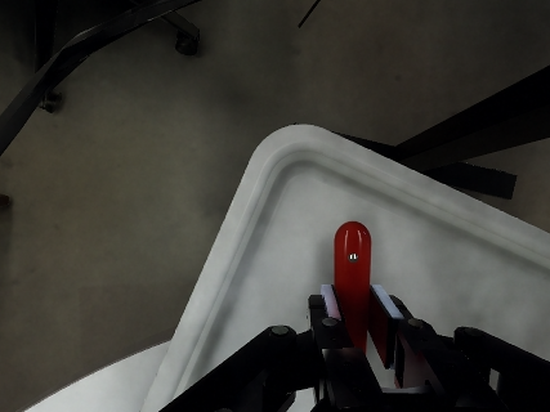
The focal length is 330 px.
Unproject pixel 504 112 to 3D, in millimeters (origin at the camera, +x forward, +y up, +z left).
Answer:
(394, 117, -288)

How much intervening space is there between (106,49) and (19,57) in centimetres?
23.8

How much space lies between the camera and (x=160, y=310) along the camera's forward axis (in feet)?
3.055

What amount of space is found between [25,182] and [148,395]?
3.313 ft

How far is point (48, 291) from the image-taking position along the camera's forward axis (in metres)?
0.939

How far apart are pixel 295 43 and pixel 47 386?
119.0cm

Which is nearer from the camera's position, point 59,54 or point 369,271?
point 59,54

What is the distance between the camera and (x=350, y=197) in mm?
192

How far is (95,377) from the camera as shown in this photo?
20.1 cm

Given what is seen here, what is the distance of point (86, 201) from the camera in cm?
93.7

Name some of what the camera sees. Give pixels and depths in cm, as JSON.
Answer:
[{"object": "chair", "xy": [0, 201], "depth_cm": 90.9}]

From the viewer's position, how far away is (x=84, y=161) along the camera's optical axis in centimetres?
93.8

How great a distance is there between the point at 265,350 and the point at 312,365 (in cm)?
1.9

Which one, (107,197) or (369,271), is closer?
(369,271)

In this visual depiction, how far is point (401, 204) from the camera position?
0.616 feet

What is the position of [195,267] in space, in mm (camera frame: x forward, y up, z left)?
(929, -172, 223)

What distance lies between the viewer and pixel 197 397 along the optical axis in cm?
8.4

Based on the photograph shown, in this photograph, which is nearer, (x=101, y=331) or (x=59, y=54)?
(x=59, y=54)
